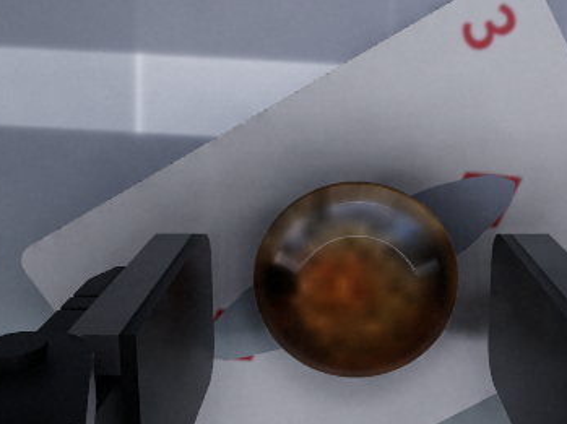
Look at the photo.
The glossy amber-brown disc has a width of 2.9 centimetres.
